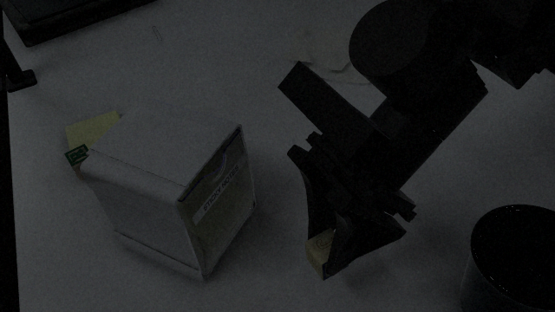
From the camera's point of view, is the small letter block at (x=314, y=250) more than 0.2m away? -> yes
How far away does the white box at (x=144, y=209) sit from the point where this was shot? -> It's 0.473m away.
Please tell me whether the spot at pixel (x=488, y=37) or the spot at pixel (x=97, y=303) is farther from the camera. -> Looks like the spot at pixel (x=97, y=303).
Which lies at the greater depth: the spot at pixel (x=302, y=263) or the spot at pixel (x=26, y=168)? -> The spot at pixel (x=26, y=168), it's more distant.
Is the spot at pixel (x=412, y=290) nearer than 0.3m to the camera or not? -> no
